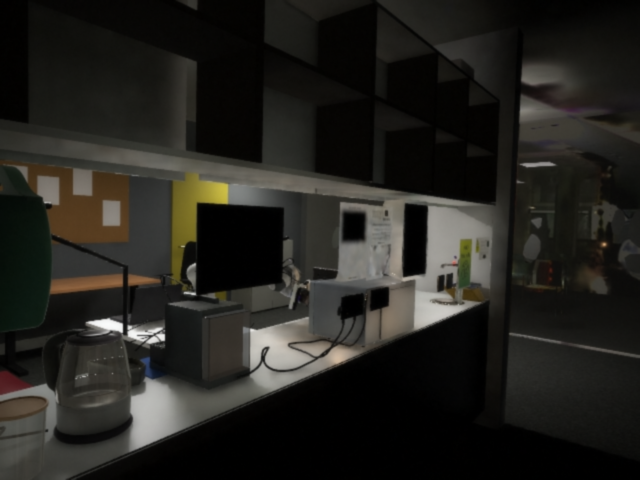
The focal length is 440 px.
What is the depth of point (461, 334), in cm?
263.4
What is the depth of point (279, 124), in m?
1.679
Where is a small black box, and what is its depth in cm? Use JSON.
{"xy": [378, 300], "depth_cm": 179.3}
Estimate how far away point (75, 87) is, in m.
1.123
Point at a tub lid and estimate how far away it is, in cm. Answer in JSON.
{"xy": [33, 403], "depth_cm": 89.2}
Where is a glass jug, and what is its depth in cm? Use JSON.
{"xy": [99, 396], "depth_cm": 100.5}
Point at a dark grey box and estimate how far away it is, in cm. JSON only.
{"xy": [218, 336], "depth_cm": 133.3}
